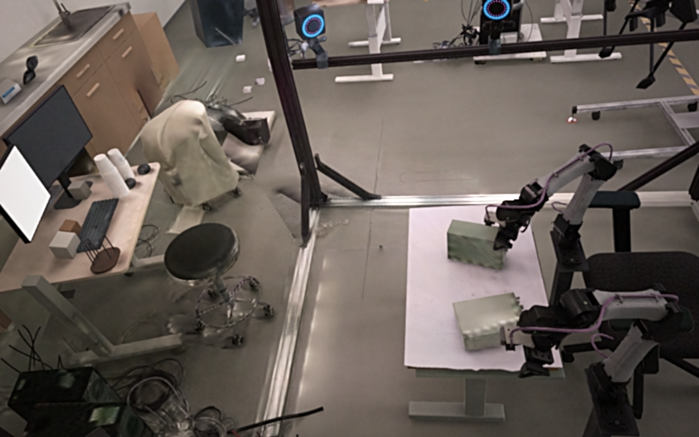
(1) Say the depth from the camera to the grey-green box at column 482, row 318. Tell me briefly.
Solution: Estimated at 172 cm.
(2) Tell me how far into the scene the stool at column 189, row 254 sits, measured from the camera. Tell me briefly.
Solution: 234 cm.
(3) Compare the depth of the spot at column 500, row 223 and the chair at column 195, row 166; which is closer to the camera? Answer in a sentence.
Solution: The spot at column 500, row 223 is nearer.
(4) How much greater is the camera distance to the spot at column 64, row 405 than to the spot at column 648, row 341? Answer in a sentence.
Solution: My estimate is 78 cm.
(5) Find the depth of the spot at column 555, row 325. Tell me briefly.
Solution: Around 120 cm.
